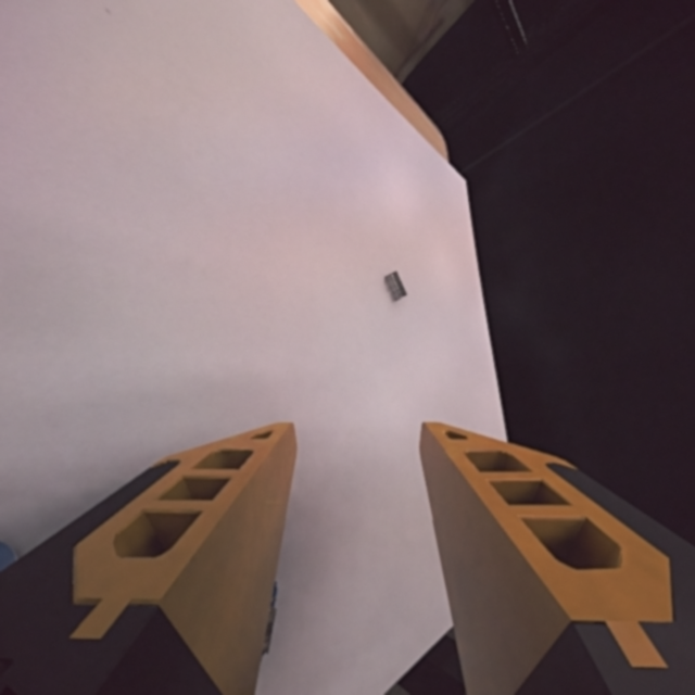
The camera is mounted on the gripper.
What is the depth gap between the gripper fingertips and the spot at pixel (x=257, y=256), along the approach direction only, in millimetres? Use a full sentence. The approach depth from the fingertips to the spot at pixel (x=257, y=256) is about 100 millimetres.
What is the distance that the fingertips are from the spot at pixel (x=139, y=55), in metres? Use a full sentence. From the end effector fingertips to the spot at pixel (x=139, y=55) it is 0.214 metres.
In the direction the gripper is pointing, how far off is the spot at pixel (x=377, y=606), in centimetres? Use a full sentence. The along-axis distance from the fingertips to the spot at pixel (x=377, y=606) works out to 0.9 centimetres.
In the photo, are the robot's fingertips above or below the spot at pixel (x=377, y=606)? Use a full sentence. In the photo, the robot's fingertips are above the spot at pixel (x=377, y=606).
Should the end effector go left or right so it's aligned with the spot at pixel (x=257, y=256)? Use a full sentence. Relative to the end effector, the spot at pixel (x=257, y=256) falls on the left.
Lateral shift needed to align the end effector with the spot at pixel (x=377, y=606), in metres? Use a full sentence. The lateral offset of the spot at pixel (x=377, y=606) from the gripper fingertips is 0.015 metres right.
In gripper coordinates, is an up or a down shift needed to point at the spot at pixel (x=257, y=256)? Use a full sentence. In the gripper's frame, the vertical direction toward the spot at pixel (x=257, y=256) is up.
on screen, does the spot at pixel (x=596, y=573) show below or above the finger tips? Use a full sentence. In the photo, the spot at pixel (x=596, y=573) is below the finger tips.
